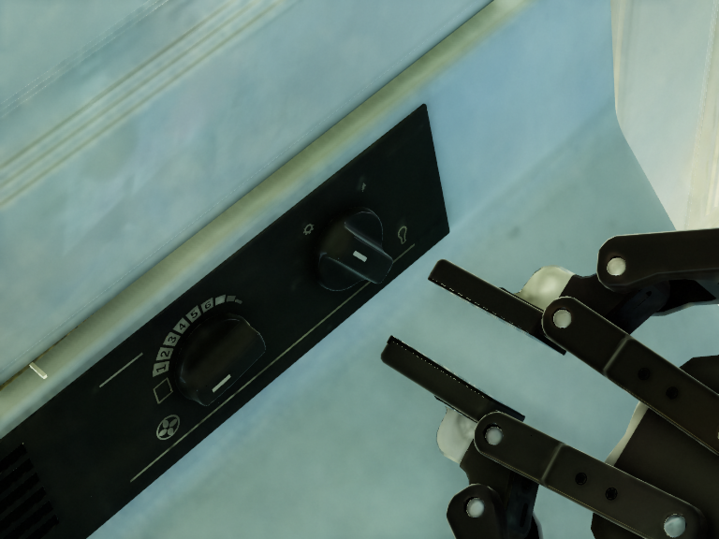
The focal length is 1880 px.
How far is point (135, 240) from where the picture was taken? 18.3 inches
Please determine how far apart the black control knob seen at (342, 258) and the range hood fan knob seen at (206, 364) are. 1.9 inches
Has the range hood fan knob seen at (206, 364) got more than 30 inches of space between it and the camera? no
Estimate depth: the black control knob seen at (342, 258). 20.2 inches
